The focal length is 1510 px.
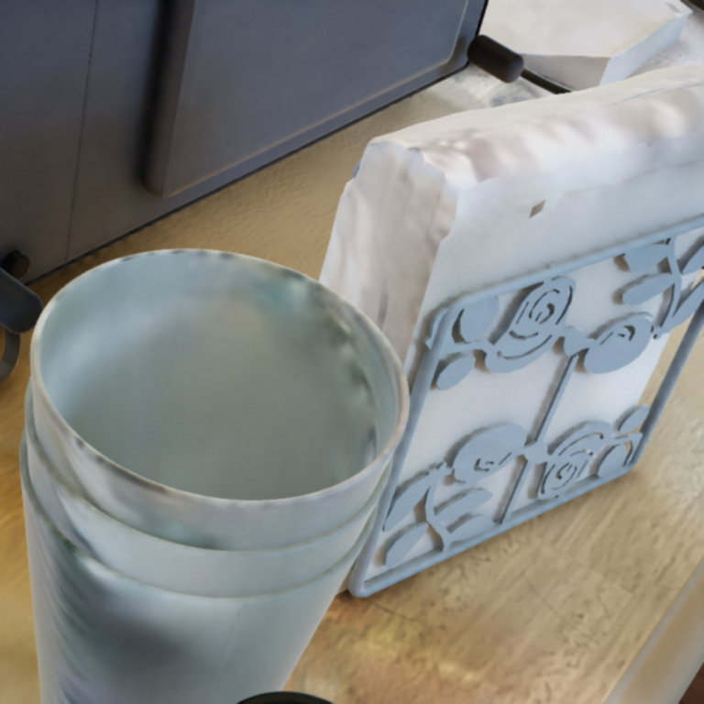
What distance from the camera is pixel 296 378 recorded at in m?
0.402

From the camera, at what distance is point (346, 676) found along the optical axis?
0.498 m

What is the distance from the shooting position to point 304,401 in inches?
15.86

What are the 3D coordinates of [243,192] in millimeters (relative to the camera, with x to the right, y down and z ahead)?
(-50, -74, 699)

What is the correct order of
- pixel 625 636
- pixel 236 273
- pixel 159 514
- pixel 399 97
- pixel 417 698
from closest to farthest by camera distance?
pixel 159 514, pixel 236 273, pixel 417 698, pixel 625 636, pixel 399 97

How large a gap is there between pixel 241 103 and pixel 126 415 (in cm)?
22.9

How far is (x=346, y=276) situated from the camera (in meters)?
0.458

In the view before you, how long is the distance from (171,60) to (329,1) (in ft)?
0.285

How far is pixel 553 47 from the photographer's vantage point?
0.845 metres

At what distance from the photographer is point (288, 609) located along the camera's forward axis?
0.355 meters

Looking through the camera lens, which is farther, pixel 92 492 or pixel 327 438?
pixel 327 438

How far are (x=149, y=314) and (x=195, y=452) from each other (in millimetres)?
49

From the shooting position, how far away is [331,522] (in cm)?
34.3

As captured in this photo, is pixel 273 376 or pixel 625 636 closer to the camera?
pixel 273 376

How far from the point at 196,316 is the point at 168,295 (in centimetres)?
1.1

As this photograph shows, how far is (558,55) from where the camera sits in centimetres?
83.8

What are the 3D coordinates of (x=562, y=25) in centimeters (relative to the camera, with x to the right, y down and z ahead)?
(12.0, -18.7, 86.3)

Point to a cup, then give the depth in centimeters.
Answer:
(296, 566), 34.5 centimeters
